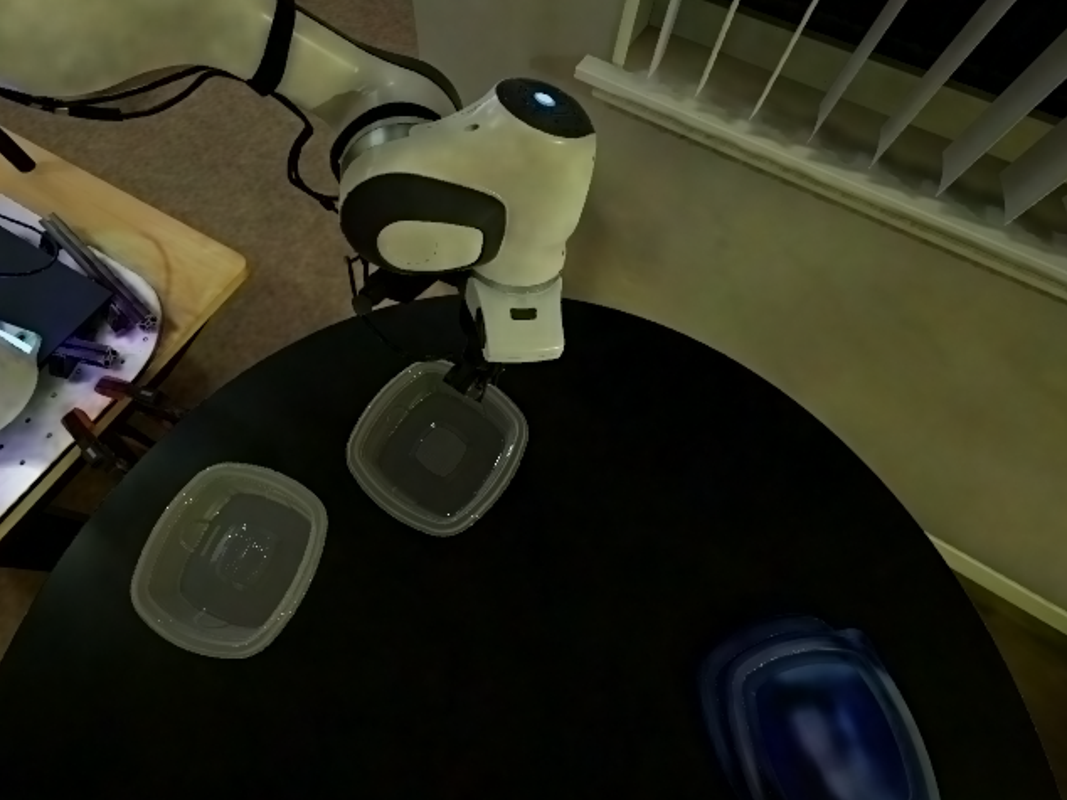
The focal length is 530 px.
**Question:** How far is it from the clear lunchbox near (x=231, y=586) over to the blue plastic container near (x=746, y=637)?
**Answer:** 54.8 centimetres

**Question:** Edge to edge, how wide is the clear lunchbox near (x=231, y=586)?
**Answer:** 17.4 centimetres

